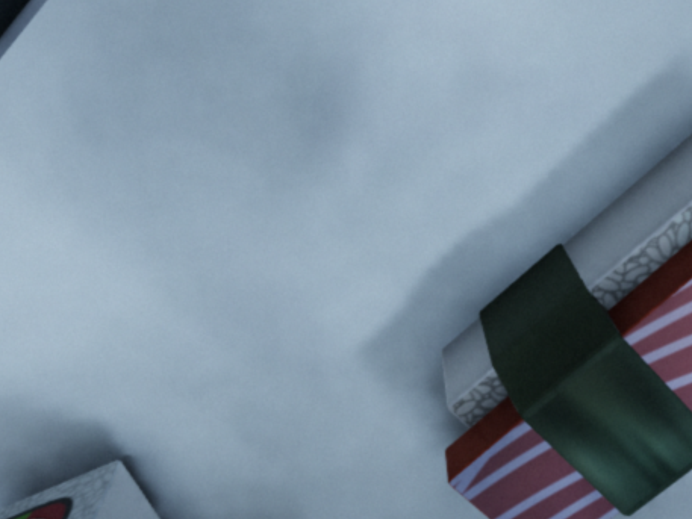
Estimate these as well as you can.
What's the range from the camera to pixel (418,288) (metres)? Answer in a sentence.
Pixel (418,288) appears at a camera distance of 0.160 m.

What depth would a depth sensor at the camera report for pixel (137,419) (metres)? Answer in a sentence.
The z-distance from the camera to pixel (137,419) is 0.173 m.

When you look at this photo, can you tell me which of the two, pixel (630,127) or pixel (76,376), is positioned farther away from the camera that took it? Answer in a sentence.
Looking at pixel (630,127) and pixel (76,376), the one further back is pixel (76,376).

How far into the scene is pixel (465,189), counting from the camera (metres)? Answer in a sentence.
Pixel (465,189) lies at roughly 0.153 m from the camera.

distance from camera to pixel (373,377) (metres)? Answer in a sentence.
Seen from the camera, pixel (373,377) lies at a depth of 0.167 m.

